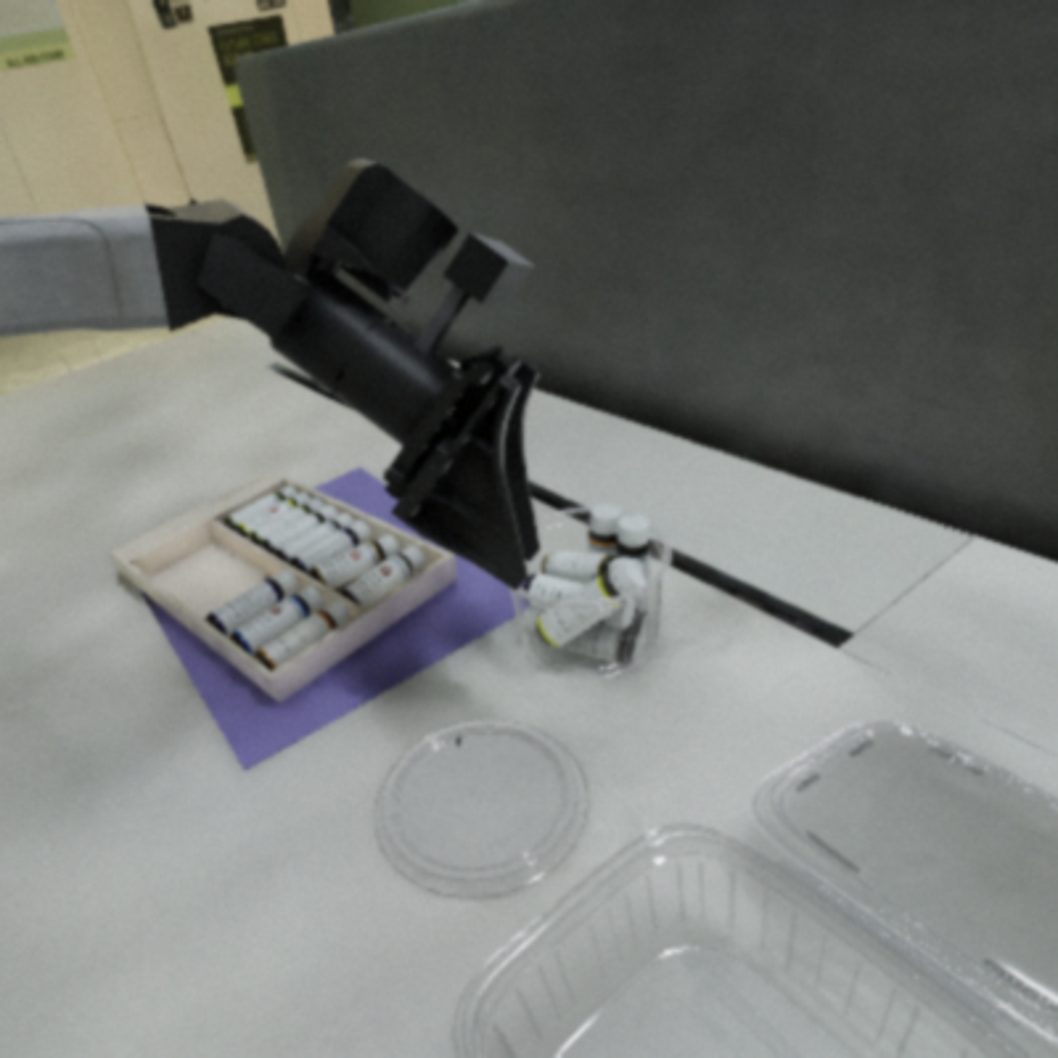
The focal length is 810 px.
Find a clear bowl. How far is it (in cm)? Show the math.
Pixel: (580, 646)
Opposite edges: (526, 649), (660, 586)
Size in the image = √((660 - 526)² + (649 - 586)²) = 148 px
Real size ≈ 10.2 cm
Distance from the camera = focal length × real size / size in the image = 810 × 10.2 / 148 = 55.8 cm
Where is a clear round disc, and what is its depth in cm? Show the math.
Pixel: (456, 821)
Opposite edges: (375, 808), (586, 808)
Size in the image = 586 - 375 = 211 px
Real size ≈ 12.2 cm
Distance from the camera = focal length × real size / size in the image = 810 × 12.2 / 211 = 46.8 cm
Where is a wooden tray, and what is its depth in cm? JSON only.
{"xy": [170, 569], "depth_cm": 75.8}
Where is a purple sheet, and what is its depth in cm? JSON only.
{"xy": [289, 720], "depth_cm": 56.0}
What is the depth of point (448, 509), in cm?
46.4
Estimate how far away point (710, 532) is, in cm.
66.3
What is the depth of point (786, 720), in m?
0.49
